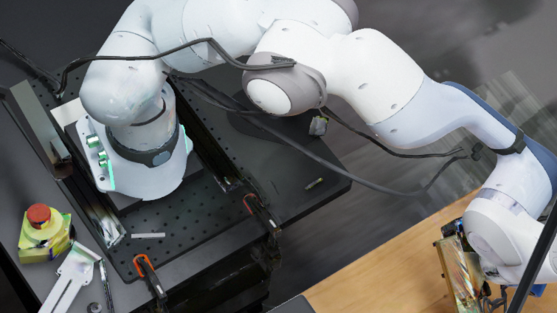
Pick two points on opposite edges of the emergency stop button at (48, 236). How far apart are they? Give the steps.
True size ≈ 9.5 cm
Edges: (43, 262), (54, 208)
Size in pixels = √((54 - 43)² + (262 - 208)²) = 55 px
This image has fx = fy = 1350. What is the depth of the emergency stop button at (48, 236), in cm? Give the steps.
Distance from the camera = focal length × true size / size in pixels = 1350 × 9.5 / 55 = 233.2 cm
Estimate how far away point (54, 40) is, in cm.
259.5
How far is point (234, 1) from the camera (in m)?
1.891
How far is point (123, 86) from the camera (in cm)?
203.3
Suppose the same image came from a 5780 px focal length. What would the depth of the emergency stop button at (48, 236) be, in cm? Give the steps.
Distance from the camera = focal length × true size / size in pixels = 5780 × 9.5 / 55 = 998.4 cm
